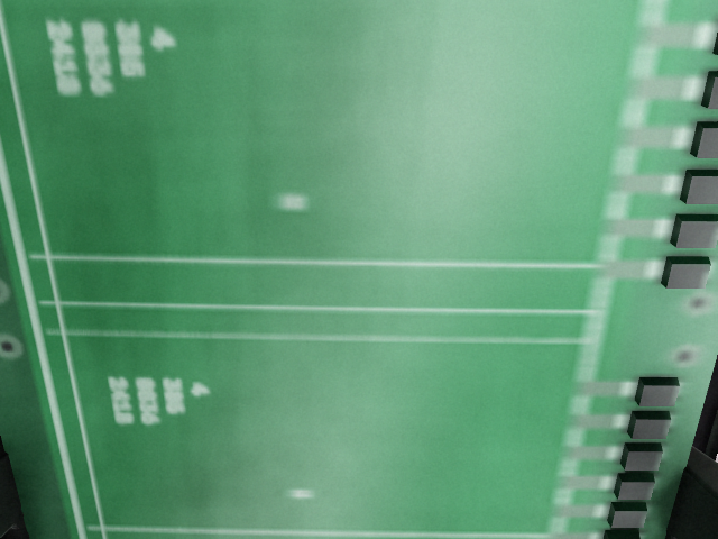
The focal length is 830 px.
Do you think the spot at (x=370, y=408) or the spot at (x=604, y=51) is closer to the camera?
The spot at (x=604, y=51).

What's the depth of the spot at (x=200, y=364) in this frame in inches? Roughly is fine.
Approx. 4 inches.

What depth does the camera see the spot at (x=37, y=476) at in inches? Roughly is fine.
Approx. 4 inches.

